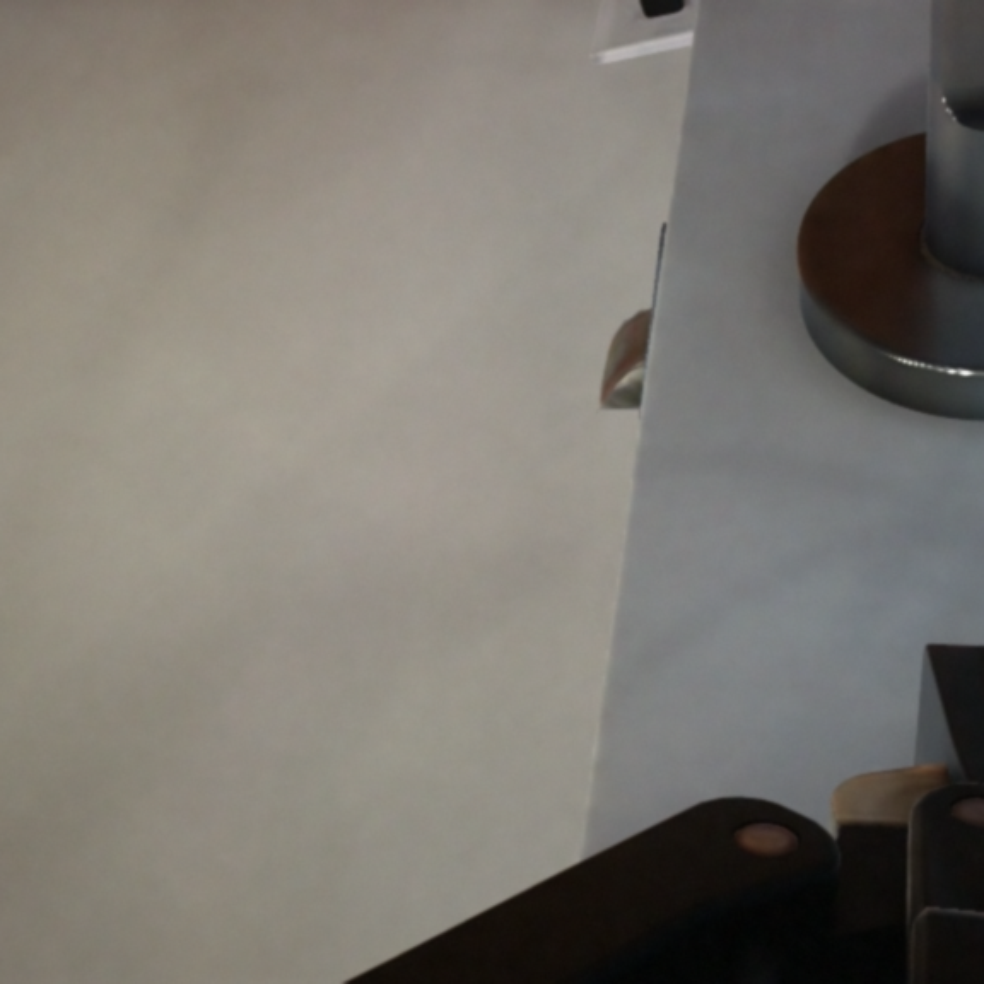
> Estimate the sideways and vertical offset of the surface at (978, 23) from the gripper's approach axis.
0.9 cm right, 7.9 cm up
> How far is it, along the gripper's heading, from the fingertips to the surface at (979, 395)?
~8.0 cm
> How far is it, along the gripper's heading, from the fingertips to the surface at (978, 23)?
~7.5 cm
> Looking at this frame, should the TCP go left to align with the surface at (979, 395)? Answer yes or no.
no
